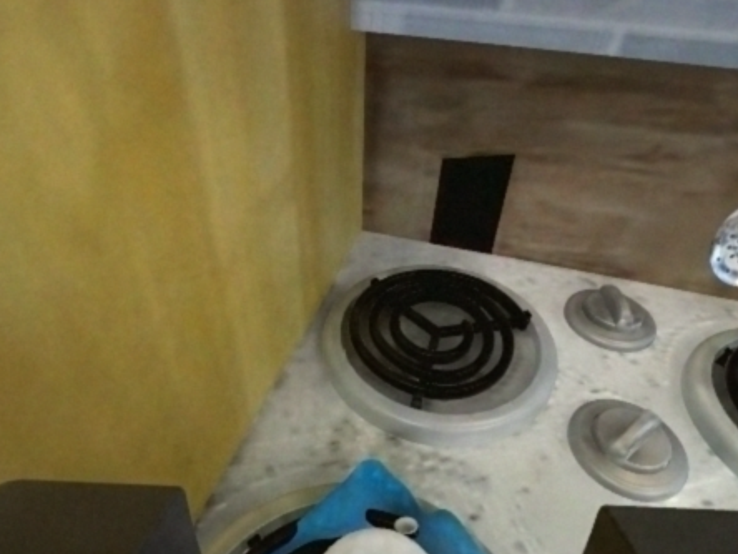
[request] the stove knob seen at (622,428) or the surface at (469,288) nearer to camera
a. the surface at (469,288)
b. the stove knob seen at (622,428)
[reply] b. the stove knob seen at (622,428)
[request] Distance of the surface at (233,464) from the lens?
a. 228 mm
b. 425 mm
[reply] a. 228 mm
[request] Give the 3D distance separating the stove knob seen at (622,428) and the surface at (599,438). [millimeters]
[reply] 14 mm
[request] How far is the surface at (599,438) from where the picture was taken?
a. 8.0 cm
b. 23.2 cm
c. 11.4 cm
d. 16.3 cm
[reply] b. 23.2 cm
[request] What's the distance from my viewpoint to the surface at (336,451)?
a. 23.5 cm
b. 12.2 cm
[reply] a. 23.5 cm
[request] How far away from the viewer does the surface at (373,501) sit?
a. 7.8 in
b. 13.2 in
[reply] a. 7.8 in
